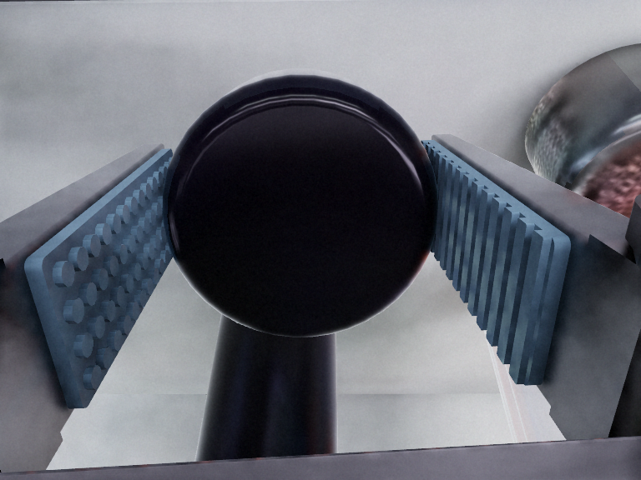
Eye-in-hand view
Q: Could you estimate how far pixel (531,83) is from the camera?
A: Pixel (531,83) sits about 174 millimetres away.
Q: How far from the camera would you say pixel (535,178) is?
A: About 73 millimetres from the camera.
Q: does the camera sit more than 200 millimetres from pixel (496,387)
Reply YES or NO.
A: YES
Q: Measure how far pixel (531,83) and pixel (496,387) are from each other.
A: 269 millimetres
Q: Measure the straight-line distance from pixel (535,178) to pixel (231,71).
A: Looks like 130 millimetres.
